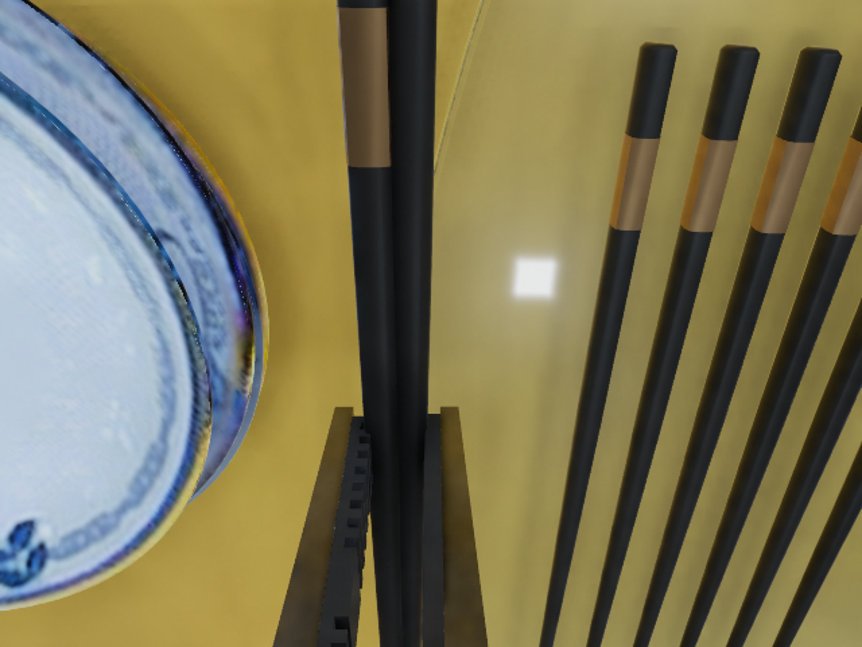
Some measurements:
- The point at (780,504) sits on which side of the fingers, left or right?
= right
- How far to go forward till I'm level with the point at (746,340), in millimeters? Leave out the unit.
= 43
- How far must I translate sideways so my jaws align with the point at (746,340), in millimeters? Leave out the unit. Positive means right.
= 87
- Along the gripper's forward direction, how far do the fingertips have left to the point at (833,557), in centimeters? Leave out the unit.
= 4.5
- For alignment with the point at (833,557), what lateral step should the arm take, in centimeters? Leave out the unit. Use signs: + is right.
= 13.5
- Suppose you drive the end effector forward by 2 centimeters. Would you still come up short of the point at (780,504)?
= yes
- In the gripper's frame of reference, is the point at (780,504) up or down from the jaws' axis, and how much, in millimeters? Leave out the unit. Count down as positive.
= 69
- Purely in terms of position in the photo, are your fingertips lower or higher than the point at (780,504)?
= higher
